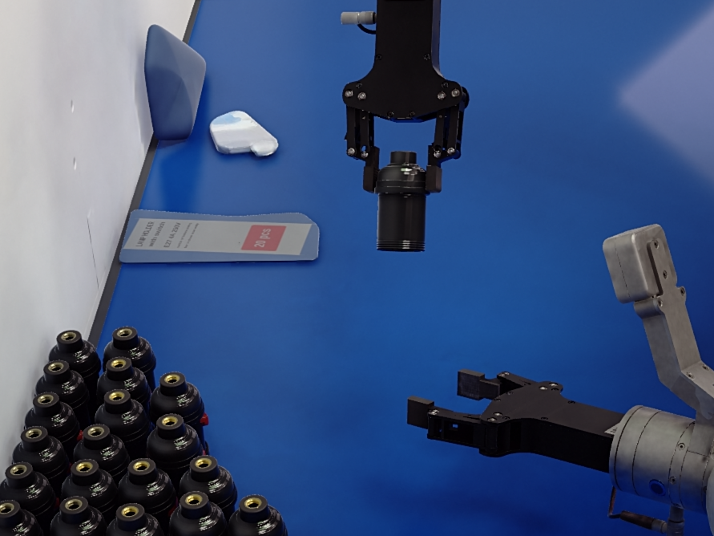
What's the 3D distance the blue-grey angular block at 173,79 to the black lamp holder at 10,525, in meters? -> 0.68
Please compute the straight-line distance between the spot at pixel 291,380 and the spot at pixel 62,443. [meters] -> 0.21
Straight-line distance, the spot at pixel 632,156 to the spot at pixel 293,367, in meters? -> 0.44
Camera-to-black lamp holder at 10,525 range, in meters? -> 1.30
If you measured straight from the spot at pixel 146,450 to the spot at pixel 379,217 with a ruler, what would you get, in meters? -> 0.24
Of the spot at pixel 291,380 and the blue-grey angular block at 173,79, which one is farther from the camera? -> blue-grey angular block at 173,79
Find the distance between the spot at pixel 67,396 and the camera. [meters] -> 1.44
